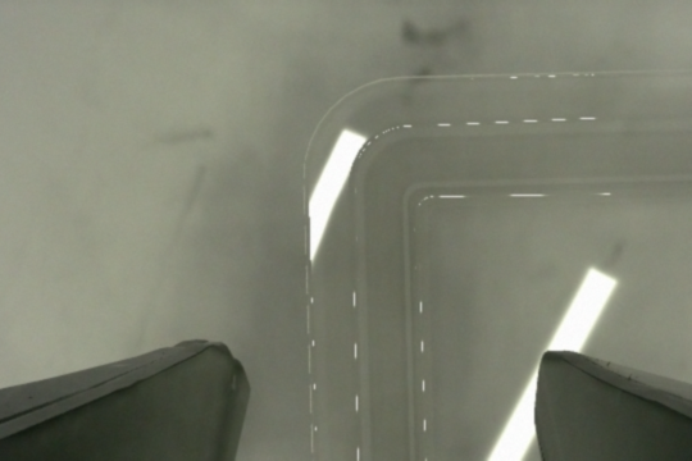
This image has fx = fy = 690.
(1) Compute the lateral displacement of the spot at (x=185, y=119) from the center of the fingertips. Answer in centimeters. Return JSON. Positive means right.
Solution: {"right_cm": -4.2}
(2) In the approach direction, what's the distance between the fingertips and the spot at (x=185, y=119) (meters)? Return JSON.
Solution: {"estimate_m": 0.054}
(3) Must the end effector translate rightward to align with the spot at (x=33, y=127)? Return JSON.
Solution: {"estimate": false}
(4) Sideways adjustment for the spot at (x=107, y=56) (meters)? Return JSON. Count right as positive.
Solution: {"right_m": -0.058}
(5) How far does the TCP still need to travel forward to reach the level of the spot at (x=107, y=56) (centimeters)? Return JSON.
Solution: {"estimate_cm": 6.1}
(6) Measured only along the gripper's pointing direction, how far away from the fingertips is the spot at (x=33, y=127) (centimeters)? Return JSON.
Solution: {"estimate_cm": 5.2}
